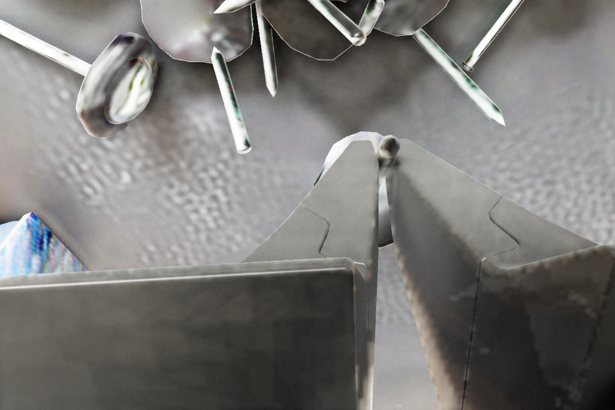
left or right from the jaws to the leaning nail at (128, 65) - Left
the thin silver nail at (480, 48) left-right relation to gripper - Right
Up/down to aim the fingers at the leaning nail at (128, 65) (camera frame) - Up
the leaning nail at (128, 65) distance from viewpoint - 5.2 inches
the thin silver nail at (480, 48) ahead of fingertips along the gripper's axis - 1.9 inches
the thin silver nail at (480, 48) vertical misalignment, end effector frame - 0.3 inches up
